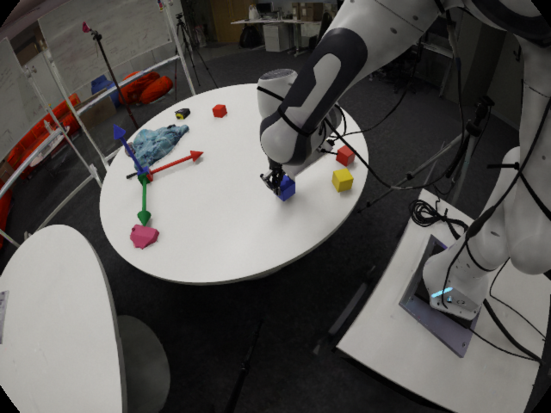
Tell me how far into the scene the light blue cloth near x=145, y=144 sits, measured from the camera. Around 92.7 cm
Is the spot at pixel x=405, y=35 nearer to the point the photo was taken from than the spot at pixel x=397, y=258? Yep
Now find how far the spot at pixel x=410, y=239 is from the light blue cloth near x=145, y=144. Around 114.6 cm
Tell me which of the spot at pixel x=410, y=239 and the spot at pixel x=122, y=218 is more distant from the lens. The spot at pixel x=122, y=218
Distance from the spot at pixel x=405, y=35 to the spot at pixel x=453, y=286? Around 49.2 cm
